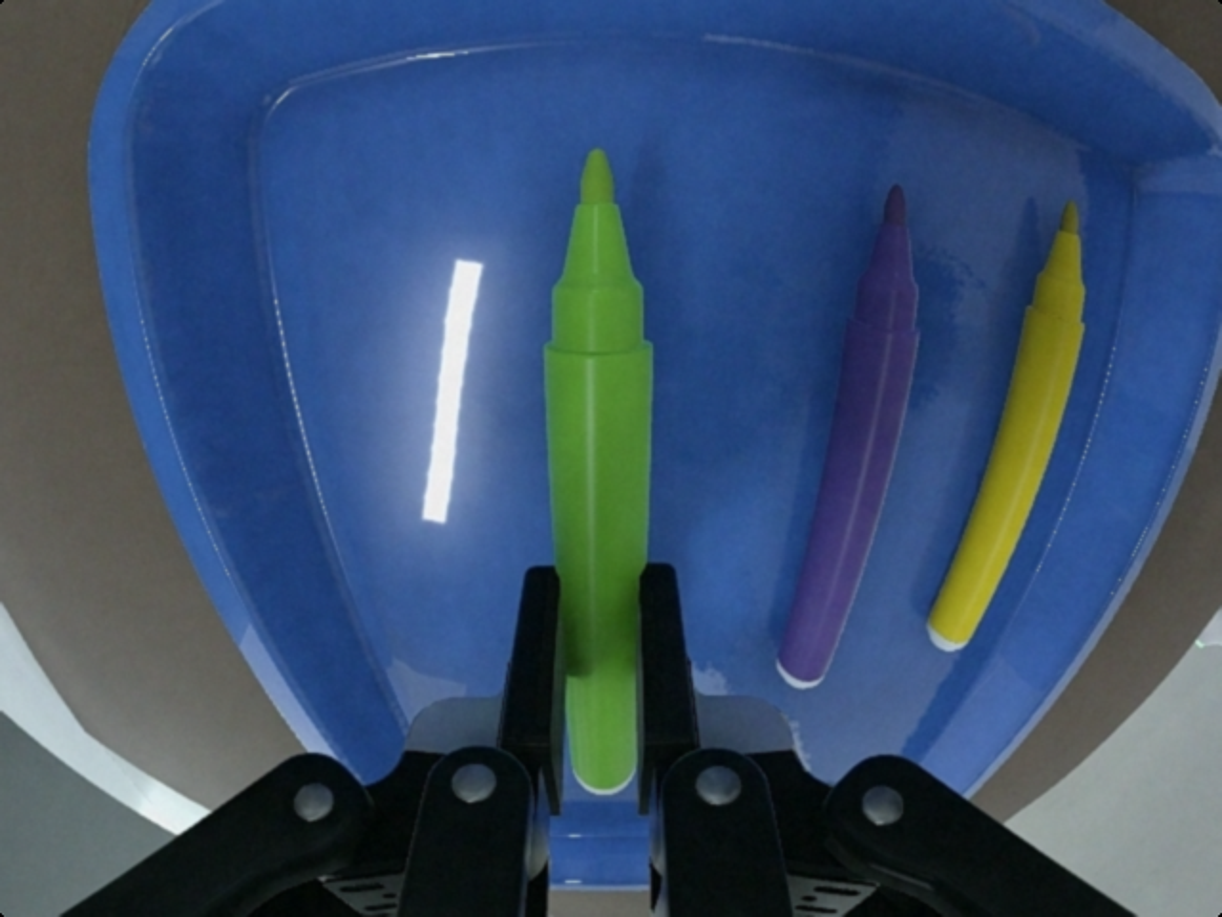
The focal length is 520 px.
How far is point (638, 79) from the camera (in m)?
0.078
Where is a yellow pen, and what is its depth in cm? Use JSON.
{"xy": [993, 518], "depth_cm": 10.7}
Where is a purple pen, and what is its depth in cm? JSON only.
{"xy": [884, 289], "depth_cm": 8.3}
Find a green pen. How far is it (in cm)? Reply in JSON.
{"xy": [589, 295], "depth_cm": 6.3}
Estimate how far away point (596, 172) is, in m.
0.061
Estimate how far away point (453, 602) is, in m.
0.132
